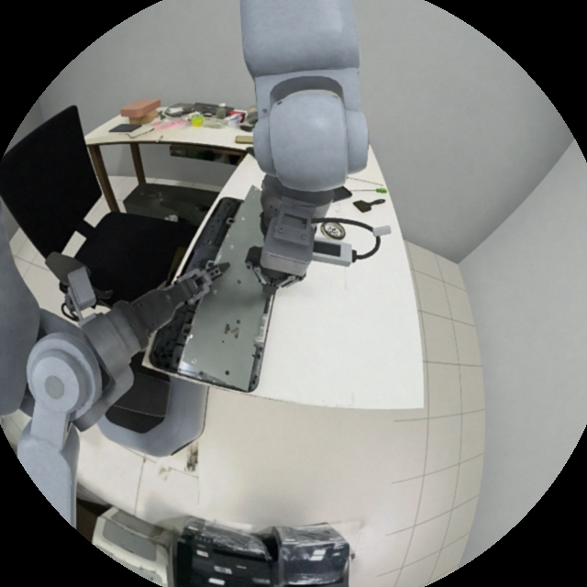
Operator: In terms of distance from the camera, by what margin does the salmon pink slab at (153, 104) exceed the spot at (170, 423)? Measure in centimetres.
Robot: I'd say 12.6cm.
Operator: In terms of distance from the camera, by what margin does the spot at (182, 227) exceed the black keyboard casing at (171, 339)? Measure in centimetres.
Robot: I'd say 45.7cm.
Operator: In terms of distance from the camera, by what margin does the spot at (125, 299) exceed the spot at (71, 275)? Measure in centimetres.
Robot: I'd say 45.8cm.
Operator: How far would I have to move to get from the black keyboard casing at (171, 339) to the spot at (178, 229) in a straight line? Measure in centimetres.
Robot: I'd say 61.9cm.
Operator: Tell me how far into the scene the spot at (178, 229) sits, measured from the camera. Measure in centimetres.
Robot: 79.3cm or so.
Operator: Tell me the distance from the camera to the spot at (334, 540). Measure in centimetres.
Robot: About 51.5cm from the camera.
